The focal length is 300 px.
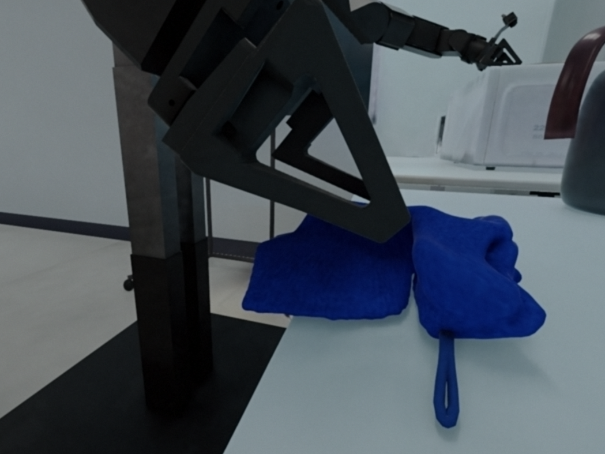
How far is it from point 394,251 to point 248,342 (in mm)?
803

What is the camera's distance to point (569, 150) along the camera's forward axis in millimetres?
392

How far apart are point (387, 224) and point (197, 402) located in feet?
2.372

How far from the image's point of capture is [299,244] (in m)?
0.163

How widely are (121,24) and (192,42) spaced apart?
4.6cm

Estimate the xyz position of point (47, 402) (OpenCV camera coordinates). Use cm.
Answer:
(-55.7, 38.2, 63.1)

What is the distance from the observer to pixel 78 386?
0.676 m

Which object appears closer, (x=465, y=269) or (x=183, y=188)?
(x=465, y=269)

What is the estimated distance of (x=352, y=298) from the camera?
135 mm

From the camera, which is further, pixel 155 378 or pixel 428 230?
pixel 155 378

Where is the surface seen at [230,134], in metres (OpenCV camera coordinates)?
(-0.025, -0.033, 0.103)

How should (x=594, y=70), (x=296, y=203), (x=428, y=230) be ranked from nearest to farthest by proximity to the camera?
(x=296, y=203) < (x=428, y=230) < (x=594, y=70)

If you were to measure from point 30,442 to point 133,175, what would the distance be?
0.545 meters

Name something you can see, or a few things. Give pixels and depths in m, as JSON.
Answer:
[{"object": "blue cloth", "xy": [321, 259], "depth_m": 0.156}]

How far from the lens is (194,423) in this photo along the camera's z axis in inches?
24.10

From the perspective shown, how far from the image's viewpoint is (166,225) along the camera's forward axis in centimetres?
52.5

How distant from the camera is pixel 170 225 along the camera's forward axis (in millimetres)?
536

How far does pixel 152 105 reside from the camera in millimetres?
109
